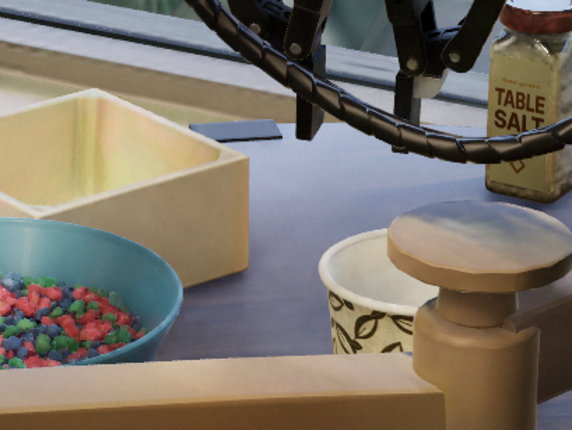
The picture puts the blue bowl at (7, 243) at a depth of 4.7 ft.
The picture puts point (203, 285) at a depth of 5.1 ft.
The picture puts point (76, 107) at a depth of 5.3 ft.
